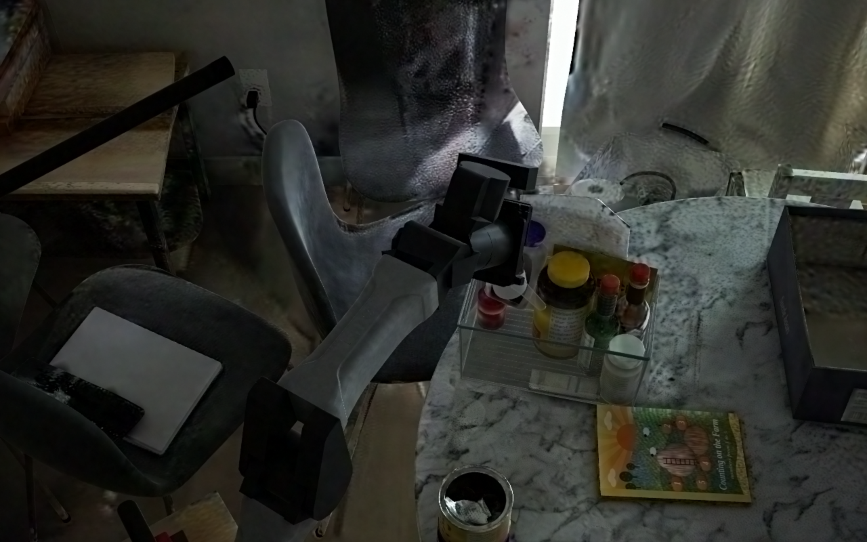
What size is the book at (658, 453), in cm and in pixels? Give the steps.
Physical size: about 19.1 cm
Opposite edges: (598, 451), (744, 458)
Size in pixels = sqrt((744 - 598)^2 + (458 - 451)^2) = 146 px
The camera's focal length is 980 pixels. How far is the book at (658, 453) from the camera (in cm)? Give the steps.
Distance = focal length * physical size / size in pixels = 980 * 19.1 / 146 = 128.2 cm
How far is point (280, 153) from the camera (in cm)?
163.6
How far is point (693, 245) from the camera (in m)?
1.559
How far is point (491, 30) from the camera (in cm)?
229.2
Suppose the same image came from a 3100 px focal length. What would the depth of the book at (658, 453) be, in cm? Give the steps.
Distance = focal length * physical size / size in pixels = 3100 * 19.1 / 146 = 405.5 cm
